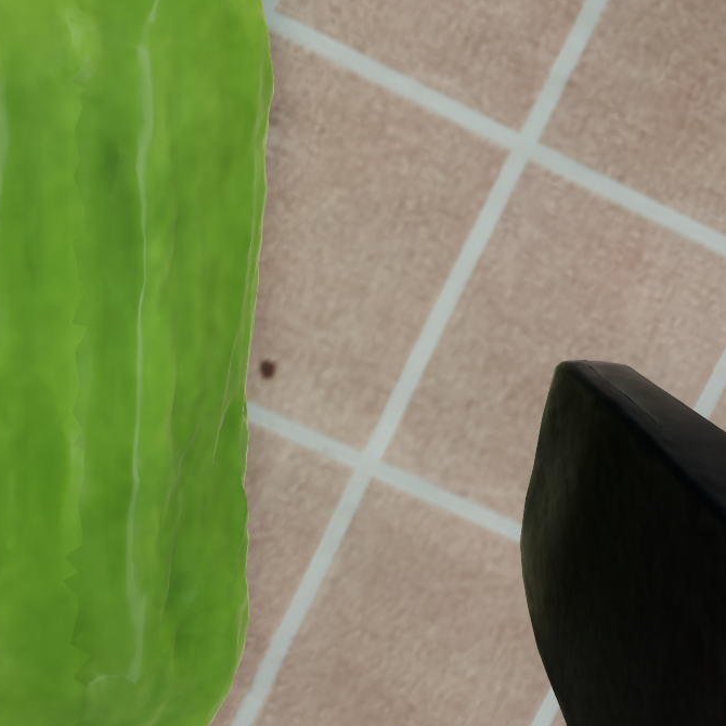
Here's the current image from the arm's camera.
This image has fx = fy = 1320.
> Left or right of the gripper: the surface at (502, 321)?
Right for the surface at (502, 321).
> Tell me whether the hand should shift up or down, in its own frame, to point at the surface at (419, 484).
It's down.
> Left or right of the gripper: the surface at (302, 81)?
Right for the surface at (302, 81).
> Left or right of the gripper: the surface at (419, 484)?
Right for the surface at (419, 484).
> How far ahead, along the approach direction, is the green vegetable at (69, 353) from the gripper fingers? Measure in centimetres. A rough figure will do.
Roughly 1 centimetre ahead of the tips.
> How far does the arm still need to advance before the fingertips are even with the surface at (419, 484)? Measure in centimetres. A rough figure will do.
Roughly 4 centimetres ahead of the tips.
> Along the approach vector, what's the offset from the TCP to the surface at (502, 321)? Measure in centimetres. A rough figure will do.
About 5 centimetres.
